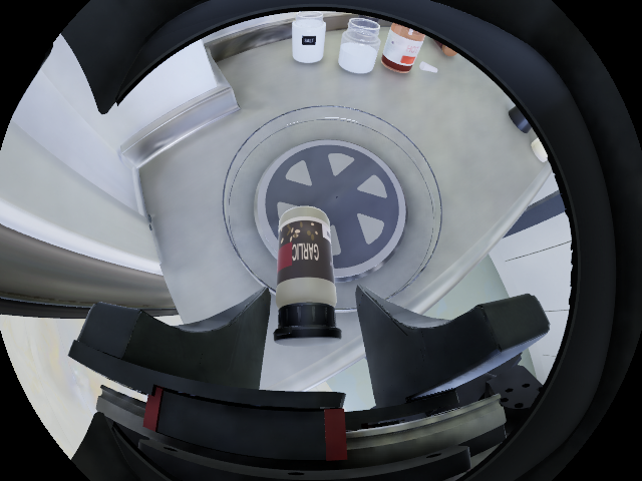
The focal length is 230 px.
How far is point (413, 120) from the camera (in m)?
0.272
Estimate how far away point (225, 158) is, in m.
0.237
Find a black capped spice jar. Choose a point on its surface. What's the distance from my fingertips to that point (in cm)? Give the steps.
Where the fingertips would meet: at (311, 284), depth ≈ 14.3 cm
Black capped spice jar: at (305, 223), depth ≈ 16.0 cm
Ahead = object depth - fingertip depth = 16.0 - 14.3 = 1.7 cm
Right of the fingertips ≈ -0.5 cm
Down from the fingertips ≈ -3.9 cm
Total distance = sqrt(ahead^2 + right^2 + down^2) = sqrt(1.7^2 + (-0.5)^2 + (-3.9)^2) = 4.3 cm
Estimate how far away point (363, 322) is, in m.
0.126
